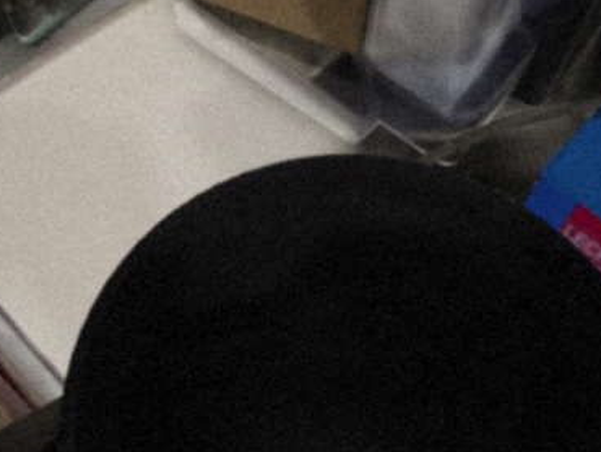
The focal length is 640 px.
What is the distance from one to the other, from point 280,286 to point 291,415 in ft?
0.216

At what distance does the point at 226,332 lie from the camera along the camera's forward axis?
0.127m

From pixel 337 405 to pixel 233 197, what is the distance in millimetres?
93

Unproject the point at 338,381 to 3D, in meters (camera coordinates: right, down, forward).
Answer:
(0.010, 0.040, 0.163)

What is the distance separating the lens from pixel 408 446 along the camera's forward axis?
6.56 inches

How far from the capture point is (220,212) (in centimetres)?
10.1

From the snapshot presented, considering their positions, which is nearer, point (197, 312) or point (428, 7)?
point (197, 312)

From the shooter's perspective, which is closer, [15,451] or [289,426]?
[15,451]

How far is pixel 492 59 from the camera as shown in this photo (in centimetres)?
36.7

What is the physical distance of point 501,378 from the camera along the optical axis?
0.120 metres

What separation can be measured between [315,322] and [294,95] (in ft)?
0.934

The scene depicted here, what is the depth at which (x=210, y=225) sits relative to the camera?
102 millimetres

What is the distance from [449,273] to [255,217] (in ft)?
0.121

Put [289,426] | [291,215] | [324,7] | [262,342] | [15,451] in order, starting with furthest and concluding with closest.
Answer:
1. [324,7]
2. [289,426]
3. [262,342]
4. [291,215]
5. [15,451]

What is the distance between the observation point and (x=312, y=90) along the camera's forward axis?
389mm

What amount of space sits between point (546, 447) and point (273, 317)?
0.057 metres

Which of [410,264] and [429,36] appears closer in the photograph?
[410,264]

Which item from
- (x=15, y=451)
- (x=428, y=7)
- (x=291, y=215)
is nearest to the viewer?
(x=15, y=451)

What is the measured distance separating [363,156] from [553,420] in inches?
2.14

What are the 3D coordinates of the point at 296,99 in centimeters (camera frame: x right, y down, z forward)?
(-0.3, -7.9, 40.9)

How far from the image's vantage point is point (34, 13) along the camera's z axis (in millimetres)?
650

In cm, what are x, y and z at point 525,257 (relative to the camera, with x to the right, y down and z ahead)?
(3.5, 0.5, 10.2)

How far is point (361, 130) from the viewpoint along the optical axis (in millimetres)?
394
